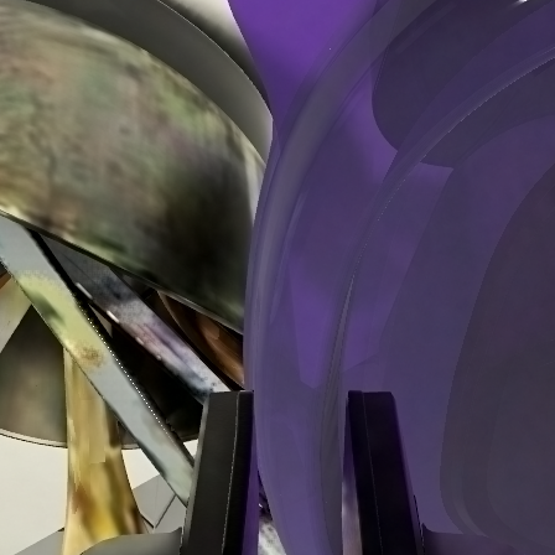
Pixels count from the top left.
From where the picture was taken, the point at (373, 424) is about fourteen centimetres away.
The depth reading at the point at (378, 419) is fourteen centimetres.
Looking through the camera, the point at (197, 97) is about forty-six centimetres away.
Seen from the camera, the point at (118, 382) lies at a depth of forty-two centimetres.
